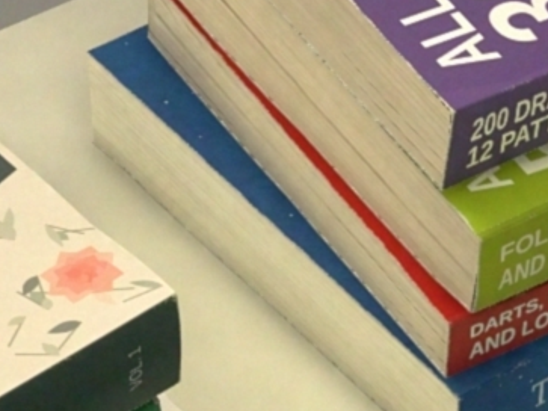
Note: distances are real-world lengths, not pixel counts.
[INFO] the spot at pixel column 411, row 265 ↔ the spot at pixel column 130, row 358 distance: 4 inches
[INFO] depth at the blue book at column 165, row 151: 29 inches
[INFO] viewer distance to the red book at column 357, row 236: 27 inches
